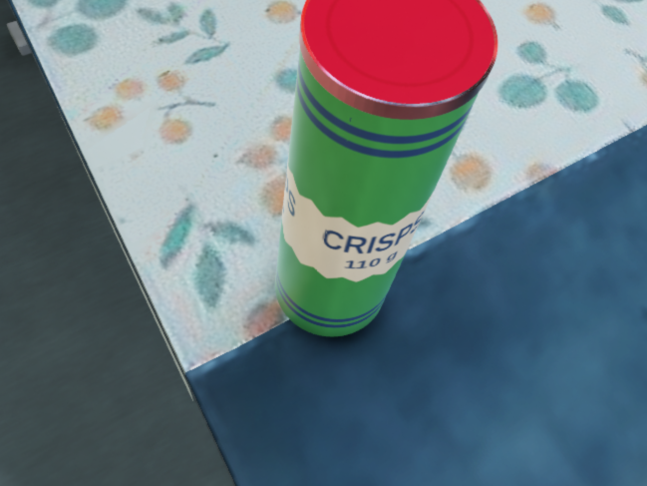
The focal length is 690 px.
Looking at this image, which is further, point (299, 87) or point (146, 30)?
point (146, 30)

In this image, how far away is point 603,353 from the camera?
15.89 inches

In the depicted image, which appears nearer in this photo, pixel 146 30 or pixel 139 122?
pixel 139 122

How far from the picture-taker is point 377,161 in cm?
24.2

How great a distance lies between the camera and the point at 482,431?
0.376m

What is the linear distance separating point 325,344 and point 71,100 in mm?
235

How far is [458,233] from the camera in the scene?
43.6cm

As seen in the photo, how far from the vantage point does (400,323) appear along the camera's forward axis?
15.87 inches

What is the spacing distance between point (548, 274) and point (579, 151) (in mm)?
102

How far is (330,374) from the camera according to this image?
386 mm

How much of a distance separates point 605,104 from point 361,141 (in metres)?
0.330

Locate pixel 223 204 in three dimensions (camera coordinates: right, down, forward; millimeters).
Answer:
(-62, -24, 432)

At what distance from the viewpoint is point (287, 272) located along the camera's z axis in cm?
35.7

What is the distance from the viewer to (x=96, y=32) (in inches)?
19.32

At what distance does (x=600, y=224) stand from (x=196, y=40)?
304 mm

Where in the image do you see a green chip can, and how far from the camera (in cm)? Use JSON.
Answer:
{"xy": [340, 163], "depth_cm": 25.0}

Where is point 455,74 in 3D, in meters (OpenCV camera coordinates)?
(0.043, -0.055, 0.223)

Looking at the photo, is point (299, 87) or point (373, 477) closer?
point (299, 87)
